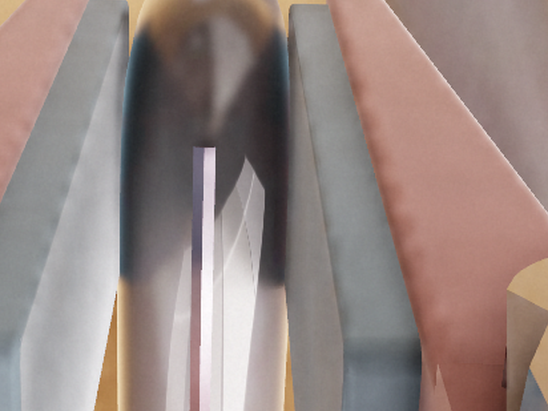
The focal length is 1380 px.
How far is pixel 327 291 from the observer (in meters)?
0.063

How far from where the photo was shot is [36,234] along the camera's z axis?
63mm

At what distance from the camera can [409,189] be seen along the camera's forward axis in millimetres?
67

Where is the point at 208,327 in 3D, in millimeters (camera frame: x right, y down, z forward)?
(-5, 9, 102)

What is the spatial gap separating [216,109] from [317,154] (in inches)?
0.96

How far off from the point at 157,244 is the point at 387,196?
0.118 ft

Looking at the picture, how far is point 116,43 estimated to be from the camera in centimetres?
9.6

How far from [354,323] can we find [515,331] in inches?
0.48

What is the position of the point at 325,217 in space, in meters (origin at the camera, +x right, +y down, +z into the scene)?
(0.002, 0.001, 0.066)

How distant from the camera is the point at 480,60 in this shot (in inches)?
6.53

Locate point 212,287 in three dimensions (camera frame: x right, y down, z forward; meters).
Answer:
(-0.005, 0.006, 0.101)

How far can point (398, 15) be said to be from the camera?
6.64 inches

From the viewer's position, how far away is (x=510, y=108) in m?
0.167

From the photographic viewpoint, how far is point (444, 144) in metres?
0.074

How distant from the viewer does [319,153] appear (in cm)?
7.5
